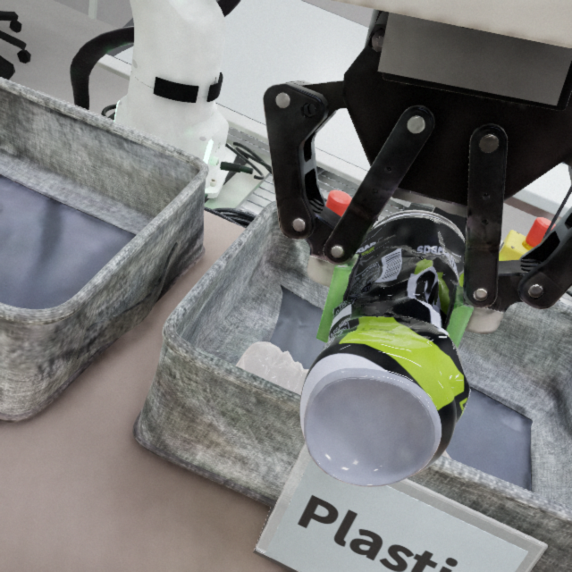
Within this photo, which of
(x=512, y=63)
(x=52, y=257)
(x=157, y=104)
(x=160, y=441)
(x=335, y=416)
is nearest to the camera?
(x=512, y=63)

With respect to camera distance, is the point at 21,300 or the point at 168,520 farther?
the point at 21,300

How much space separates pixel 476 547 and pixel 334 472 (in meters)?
0.126

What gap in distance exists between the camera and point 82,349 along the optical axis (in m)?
0.343

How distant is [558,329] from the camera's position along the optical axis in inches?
17.40

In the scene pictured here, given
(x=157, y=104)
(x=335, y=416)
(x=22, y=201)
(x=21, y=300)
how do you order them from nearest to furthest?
(x=335, y=416)
(x=21, y=300)
(x=22, y=201)
(x=157, y=104)

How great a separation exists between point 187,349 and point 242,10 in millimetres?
958

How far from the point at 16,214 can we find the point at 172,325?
9.87 inches

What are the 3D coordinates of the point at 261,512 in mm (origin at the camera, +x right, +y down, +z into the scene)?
(-14, 132, 325)

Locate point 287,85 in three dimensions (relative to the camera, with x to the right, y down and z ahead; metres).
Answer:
(0.000, -0.073, 0.203)

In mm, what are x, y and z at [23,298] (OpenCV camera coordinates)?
(-184, 8, 392)

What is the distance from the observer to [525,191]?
106.5 cm

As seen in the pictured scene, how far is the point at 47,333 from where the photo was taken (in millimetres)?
299

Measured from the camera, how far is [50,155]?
0.495 meters

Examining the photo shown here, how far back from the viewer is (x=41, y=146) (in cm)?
49.3

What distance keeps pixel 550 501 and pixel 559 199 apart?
94.4 centimetres

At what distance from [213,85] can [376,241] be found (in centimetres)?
50.7

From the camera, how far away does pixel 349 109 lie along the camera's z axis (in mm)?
206

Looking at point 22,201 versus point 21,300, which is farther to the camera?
point 22,201

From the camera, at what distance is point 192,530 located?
0.306 m

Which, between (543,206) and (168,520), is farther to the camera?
(543,206)

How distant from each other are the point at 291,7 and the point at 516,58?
104.4 centimetres

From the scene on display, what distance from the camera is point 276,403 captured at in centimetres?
27.5
